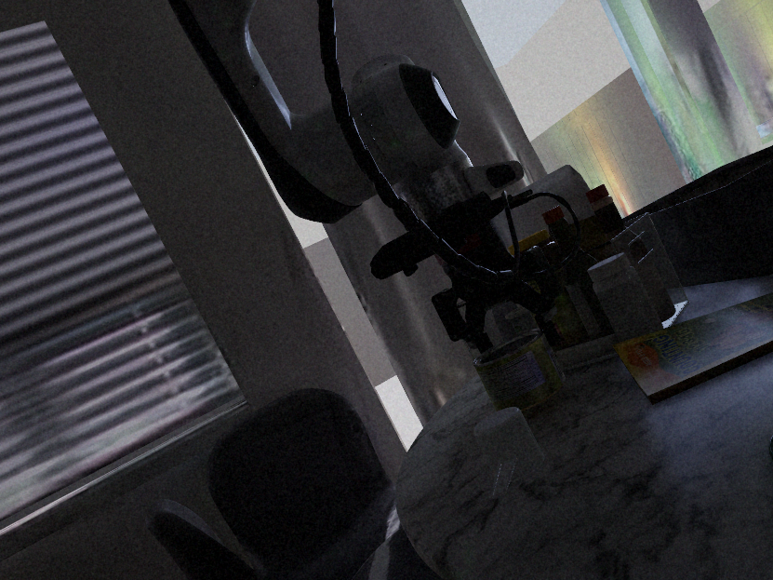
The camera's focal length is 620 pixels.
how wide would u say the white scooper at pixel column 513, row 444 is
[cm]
4.4
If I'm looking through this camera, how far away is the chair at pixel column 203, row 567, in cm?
73.4
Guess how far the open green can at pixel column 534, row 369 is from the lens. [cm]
63.1
